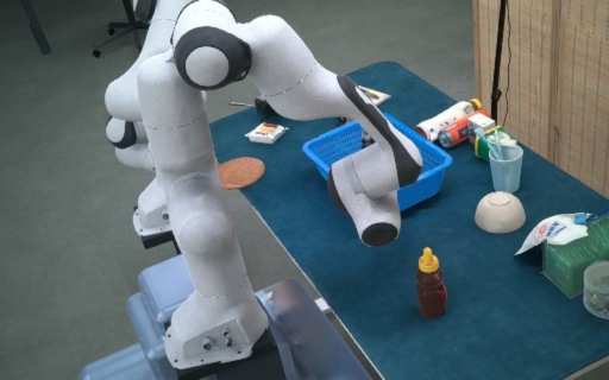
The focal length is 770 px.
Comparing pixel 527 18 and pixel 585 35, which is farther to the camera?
pixel 527 18

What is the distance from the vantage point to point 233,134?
2379 mm

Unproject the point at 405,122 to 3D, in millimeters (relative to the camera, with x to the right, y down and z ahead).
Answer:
(296, -198, 2261)

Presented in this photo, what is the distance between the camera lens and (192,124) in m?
1.313

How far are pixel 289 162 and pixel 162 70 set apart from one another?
954mm

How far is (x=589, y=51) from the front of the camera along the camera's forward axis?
8.419 ft

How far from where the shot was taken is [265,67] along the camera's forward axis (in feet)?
4.150

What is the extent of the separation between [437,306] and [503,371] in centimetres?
19.2

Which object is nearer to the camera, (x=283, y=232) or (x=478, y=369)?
(x=478, y=369)

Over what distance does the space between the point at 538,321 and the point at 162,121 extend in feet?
2.749

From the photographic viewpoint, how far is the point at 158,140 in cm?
132.2

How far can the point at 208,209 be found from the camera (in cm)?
135.3

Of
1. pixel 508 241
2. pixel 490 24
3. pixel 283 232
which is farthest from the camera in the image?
pixel 490 24

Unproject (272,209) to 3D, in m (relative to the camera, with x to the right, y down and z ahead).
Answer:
(-0.083, 0.051, 2.014)

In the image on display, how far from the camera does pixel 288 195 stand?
2.056m

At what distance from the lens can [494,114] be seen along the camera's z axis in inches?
97.95

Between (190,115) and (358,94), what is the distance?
0.292m
